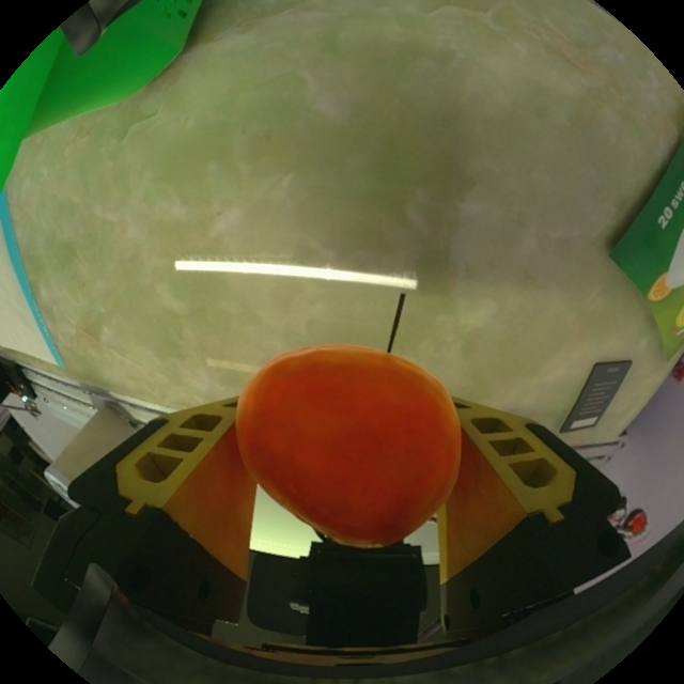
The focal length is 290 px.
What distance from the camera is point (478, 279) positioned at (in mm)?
133

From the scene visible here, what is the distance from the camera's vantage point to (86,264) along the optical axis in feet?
0.466

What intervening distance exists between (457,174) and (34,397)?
0.580 m

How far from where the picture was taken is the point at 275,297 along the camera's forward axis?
0.151m

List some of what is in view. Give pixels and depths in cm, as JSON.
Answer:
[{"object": "orange fruit", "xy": [310, 407], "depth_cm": 5.1}, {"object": "thin dark grey slab", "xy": [600, 384], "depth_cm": 16.3}]

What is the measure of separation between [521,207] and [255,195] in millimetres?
122

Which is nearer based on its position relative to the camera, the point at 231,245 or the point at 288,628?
the point at 231,245

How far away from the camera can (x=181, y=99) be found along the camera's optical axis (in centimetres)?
8.7

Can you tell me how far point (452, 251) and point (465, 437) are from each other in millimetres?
92

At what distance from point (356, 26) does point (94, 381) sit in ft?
1.124

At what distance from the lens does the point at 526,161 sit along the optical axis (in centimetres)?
9.4

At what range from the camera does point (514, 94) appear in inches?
3.00

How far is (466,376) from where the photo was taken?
0.173m

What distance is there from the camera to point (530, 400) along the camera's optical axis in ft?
0.597

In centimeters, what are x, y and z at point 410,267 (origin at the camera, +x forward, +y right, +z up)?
(13.4, 3.3, 3.5)

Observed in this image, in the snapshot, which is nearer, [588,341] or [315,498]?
[315,498]

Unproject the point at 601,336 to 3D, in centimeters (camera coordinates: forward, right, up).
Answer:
(14.2, 17.3, 0.4)

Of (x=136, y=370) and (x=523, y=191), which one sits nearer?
(x=523, y=191)
